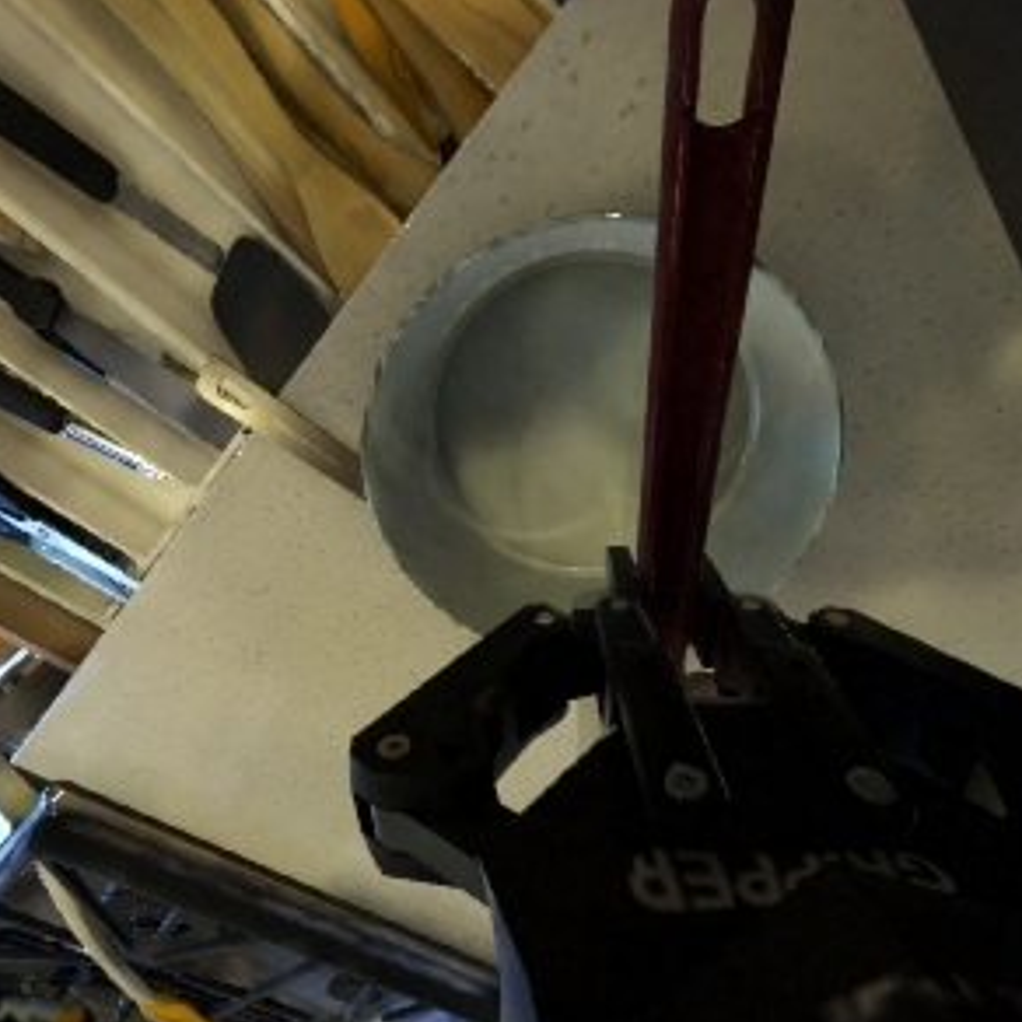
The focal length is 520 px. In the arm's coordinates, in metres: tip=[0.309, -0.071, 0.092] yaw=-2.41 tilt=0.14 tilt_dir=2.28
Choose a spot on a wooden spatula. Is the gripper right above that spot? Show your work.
Wooden spatula: at (197, 75)
Going straight down, the gripper lands at: (622, 465)
Error right in the picture ≈ -0.227 m
Error up in the picture ≈ 0.170 m
Picture right, in the arm's axes = (cos(yaw), sin(yaw)) = (cos(-2.41), sin(-2.41)) = (-0.744, -0.668)
Picture up, in the arm's axes = (-sin(yaw), cos(yaw)) = (0.668, -0.744)
Move = error right × picture right + error up × picture up = -0.227 × (-0.744, -0.668) + 0.170 × (0.668, -0.744) = (0.282, 0.025) m
Target = tip + move = (0.309, -0.071) + (0.282, 0.025) = (0.591, -0.046) m
Distance to move = √(0.282² + 0.025²) = 0.283 m
Lined up (within 0.02 m)? 0.283 ≥ 0.02, so no
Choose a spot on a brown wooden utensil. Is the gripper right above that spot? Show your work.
Brown wooden utensil: at (453, 113)
Going straight down, the gripper lands at: (622, 465)
Error right in the picture ≈ -0.087 m
Error up in the picture ≈ 0.149 m
Picture right, in the arm's axes = (cos(yaw), sin(yaw)) = (cos(-2.41), sin(-2.41)) = (-0.744, -0.668)
Picture up, in the arm's axes = (-sin(yaw), cos(yaw)) = (0.668, -0.744)
Move = error right × picture right + error up × picture up = -0.087 × (-0.744, -0.668) + 0.149 × (0.668, -0.744) = (0.164, -0.053) m
Target = tip + move = (0.309, -0.071) + (0.164, -0.053) = (0.473, -0.124) m
Distance to move = √(0.164² + (-0.053)²) = 0.172 m
Lined up (within 0.02 m)? 0.172 ≥ 0.02, so no
